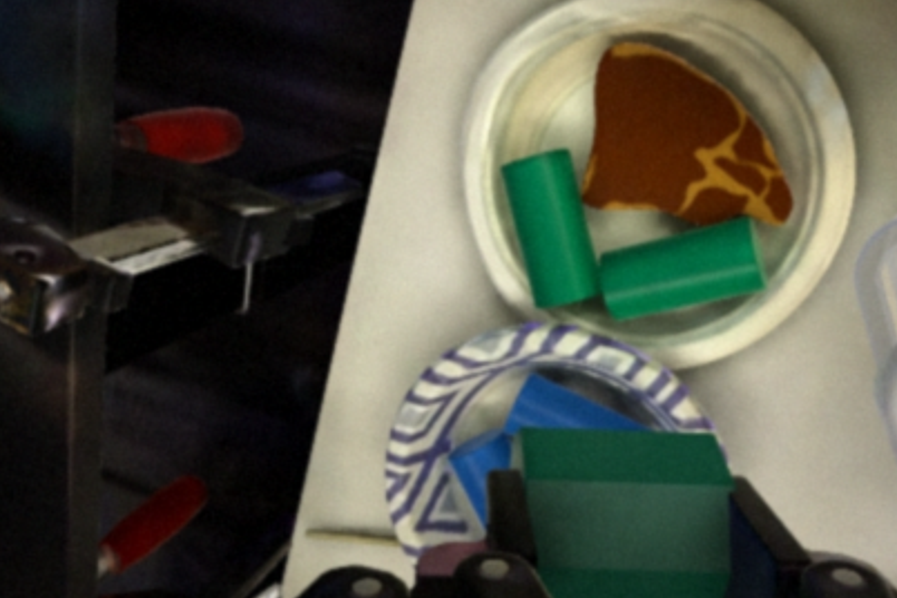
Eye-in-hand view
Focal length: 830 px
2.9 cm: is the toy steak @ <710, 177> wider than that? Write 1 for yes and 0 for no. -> 1
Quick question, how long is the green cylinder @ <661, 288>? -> close to 6.2 cm
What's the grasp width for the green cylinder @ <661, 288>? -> Something like 2.8 cm.
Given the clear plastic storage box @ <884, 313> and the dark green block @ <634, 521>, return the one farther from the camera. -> The clear plastic storage box, I'd say.
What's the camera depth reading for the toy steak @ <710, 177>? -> It's roughly 31.9 cm from the lens.
